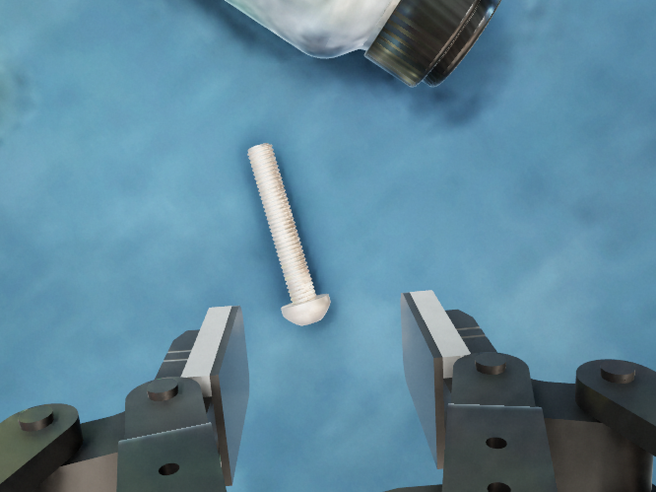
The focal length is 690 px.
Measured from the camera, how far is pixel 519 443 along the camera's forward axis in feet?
0.27

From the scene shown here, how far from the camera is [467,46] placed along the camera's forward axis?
0.17 metres

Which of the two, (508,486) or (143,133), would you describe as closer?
(508,486)

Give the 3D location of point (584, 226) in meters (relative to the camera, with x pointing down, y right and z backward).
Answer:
(-0.006, 0.082, -0.220)

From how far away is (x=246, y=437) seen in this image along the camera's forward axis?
21.5cm

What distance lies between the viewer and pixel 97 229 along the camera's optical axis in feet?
0.68

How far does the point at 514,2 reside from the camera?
21.2cm

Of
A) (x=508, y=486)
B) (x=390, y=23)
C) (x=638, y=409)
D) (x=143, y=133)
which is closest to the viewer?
(x=508, y=486)

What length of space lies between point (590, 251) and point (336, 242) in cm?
8.2

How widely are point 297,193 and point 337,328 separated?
0.143 feet

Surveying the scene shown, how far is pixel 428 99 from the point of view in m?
0.21

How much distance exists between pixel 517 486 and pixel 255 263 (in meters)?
0.14

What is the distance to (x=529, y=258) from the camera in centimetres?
21.9

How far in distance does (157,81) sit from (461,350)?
0.13 m

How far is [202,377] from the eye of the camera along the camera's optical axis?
119 millimetres

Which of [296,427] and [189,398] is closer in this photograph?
[189,398]

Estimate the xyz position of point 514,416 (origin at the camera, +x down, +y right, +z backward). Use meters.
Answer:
(0.022, 0.024, -0.088)
